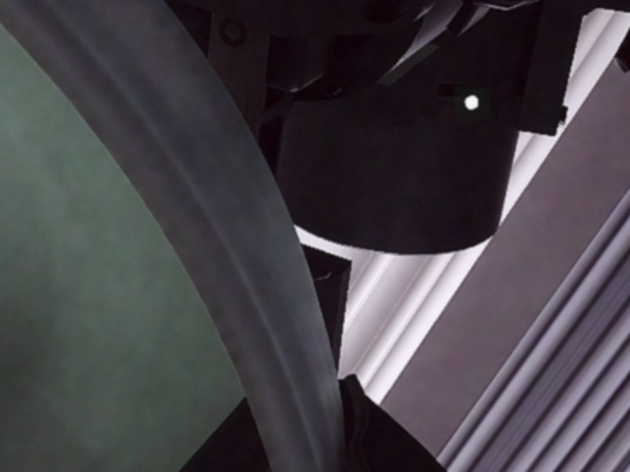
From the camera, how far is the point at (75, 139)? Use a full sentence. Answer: The camera's distance to the point at (75, 139) comes out to 15.0 centimetres.
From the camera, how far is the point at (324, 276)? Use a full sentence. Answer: The camera's distance to the point at (324, 276) comes out to 25.7 centimetres.
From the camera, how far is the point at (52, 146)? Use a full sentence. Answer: The camera's distance to the point at (52, 146) comes out to 15.2 centimetres.
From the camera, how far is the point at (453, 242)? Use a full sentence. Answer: The camera's distance to the point at (453, 242) comes out to 36.4 centimetres.
